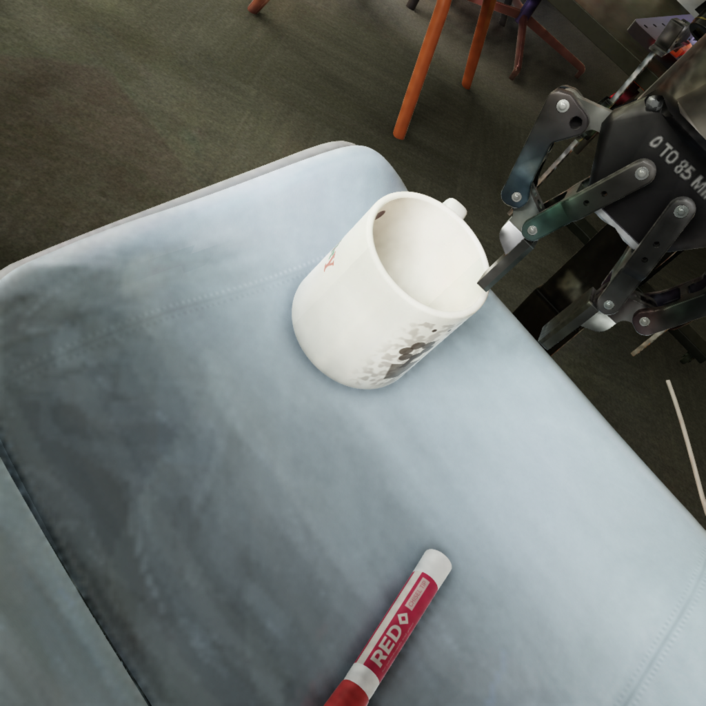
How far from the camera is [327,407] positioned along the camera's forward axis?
16.05 inches

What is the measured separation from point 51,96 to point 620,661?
1.406 m

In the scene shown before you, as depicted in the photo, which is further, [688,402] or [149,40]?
[688,402]

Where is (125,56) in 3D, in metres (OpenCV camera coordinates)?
(-0.533, -0.695, 1.464)

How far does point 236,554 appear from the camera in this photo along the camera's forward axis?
1.083 feet

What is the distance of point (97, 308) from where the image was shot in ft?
1.167

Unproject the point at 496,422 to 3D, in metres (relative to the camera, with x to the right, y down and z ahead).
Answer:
(0.107, 0.052, 0.467)

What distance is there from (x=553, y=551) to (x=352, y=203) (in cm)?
29.0

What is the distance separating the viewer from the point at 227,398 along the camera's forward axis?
375 millimetres

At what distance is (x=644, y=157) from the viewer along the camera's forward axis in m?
0.290

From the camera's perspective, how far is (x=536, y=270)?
1711 mm

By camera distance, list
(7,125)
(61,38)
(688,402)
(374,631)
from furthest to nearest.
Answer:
(688,402)
(61,38)
(7,125)
(374,631)

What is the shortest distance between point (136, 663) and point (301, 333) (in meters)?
0.209

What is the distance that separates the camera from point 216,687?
11.66 inches

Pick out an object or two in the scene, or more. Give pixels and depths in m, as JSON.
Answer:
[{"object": "white mug", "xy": [396, 293], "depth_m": 0.343}, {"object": "marker", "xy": [409, 601], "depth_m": 0.344}, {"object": "chair", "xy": [403, 124], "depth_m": 1.755}]

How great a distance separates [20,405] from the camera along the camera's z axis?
0.326m

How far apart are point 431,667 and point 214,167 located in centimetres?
124.9

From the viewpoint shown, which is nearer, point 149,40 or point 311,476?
point 311,476
